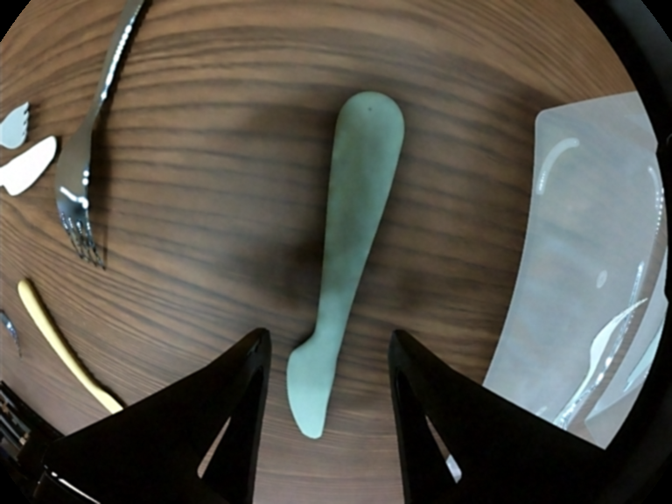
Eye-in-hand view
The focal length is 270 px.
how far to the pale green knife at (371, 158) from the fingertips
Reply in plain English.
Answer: I'd put it at 6.6 centimeters.
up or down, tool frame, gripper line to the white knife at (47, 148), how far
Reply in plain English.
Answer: Should be 8.7 centimeters up.
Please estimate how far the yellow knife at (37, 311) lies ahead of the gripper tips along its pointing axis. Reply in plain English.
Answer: Roughly 0.7 centimeters ahead of the tips.
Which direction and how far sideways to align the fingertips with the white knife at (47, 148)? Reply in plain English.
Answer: Around 14.0 centimeters left.
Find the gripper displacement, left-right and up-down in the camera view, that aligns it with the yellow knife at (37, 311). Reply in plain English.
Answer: The offset is 20.2 centimeters left and 0.9 centimeters down.
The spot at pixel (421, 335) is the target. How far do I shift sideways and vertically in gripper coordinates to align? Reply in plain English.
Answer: In the gripper's own frame, pointing the fingers straight at the spot at pixel (421, 335) calls for a shift of 4.1 centimeters right and 1.2 centimeters down.
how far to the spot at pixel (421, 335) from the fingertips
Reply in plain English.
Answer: Something like 4.6 centimeters.
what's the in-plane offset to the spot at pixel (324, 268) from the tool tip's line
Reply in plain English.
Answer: 0.2 centimeters left and 2.6 centimeters up in the gripper's frame.
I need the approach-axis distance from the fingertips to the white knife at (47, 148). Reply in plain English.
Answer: About 1.5 centimeters.
